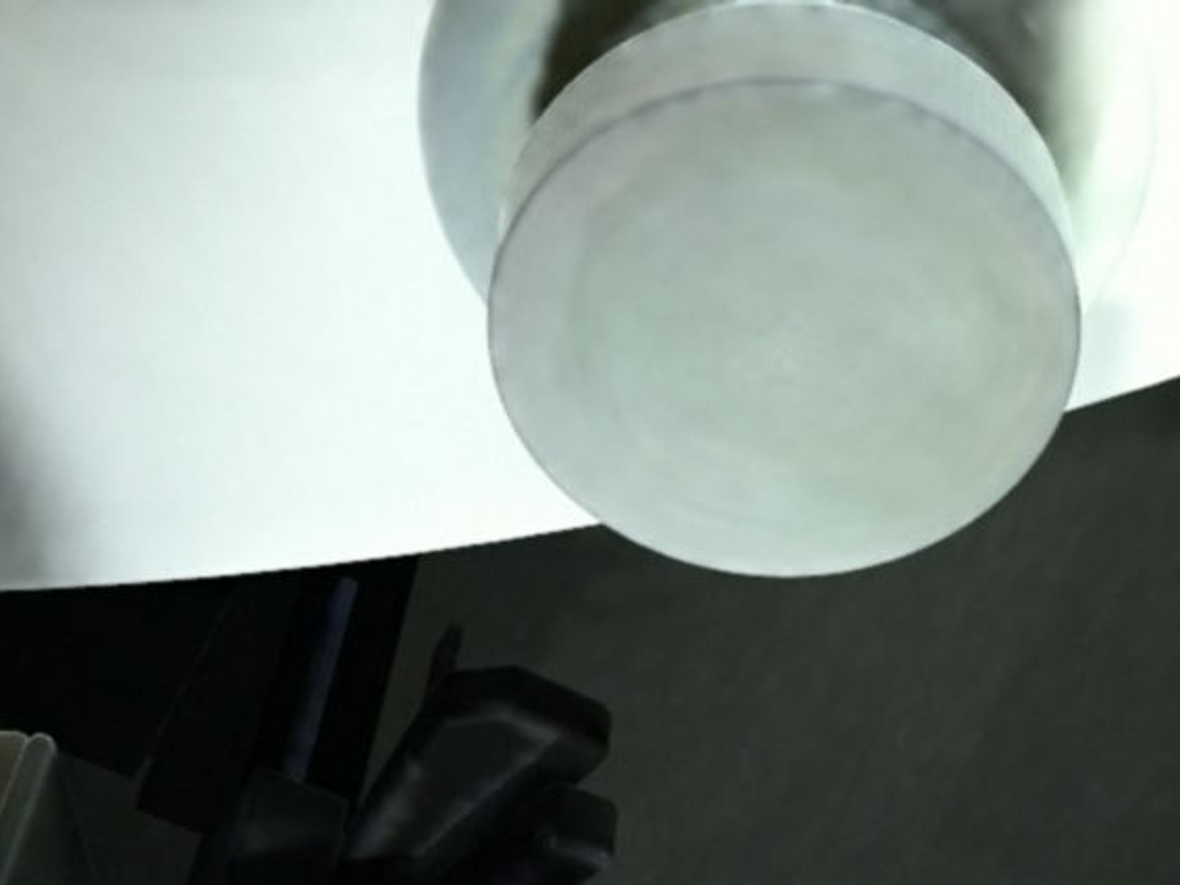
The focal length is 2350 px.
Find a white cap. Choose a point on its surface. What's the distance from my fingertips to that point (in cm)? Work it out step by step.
Where the fingertips would meet: at (730, 790), depth ≈ 12.3 cm
White cap: at (883, 281), depth ≈ 15.3 cm
Forward = object depth - fingertip depth = 15.3 - 12.3 = 3.0 cm
Right of the fingertips ≈ 0.9 cm
Down from the fingertips ≈ -3.1 cm
Straight-line distance = sqrt(forward^2 + right^2 + down^2) = sqrt(3.0^2 + 0.9^2 + (-3.1)^2) = 4.4 cm
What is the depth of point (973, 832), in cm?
183.7
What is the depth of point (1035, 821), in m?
1.83
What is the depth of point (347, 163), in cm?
25.8
